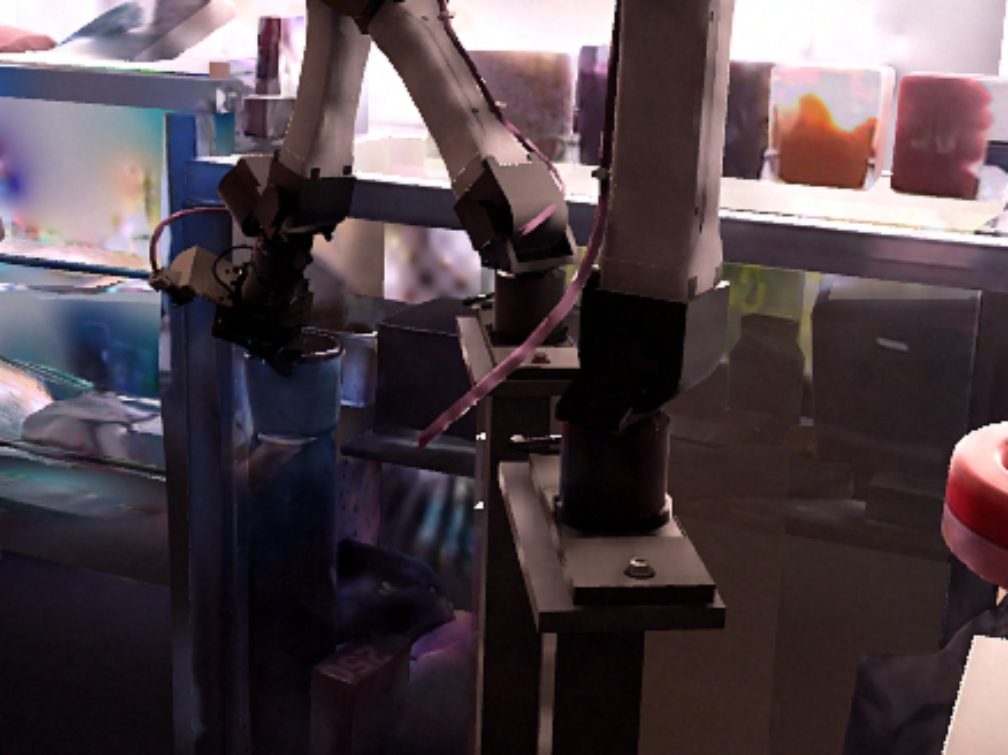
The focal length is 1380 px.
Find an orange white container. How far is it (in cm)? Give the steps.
Location: (806, 120)
Opposite edges: (824, 186), (834, 64)
Apparent size = √((834 − 824)² + (186 − 64)²) = 122 px
Real size ≈ 13.6 cm
Distance from the camera = focal length × real size ÷ apparent size = 1380 × 13.6 ÷ 122 = 153.8 cm
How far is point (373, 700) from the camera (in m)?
1.743
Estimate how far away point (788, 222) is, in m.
1.339
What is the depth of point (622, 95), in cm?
73.4
